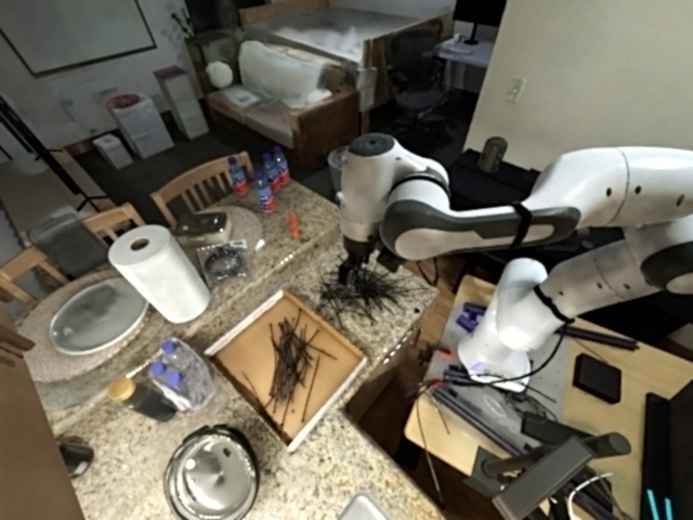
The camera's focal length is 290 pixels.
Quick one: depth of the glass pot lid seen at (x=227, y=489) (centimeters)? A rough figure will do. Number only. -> 71
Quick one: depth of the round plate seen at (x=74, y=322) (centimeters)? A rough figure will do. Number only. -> 91
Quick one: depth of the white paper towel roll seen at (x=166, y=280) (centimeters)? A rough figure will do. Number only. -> 78
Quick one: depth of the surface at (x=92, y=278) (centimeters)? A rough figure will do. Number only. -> 103
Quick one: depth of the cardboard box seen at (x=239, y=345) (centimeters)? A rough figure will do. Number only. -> 99
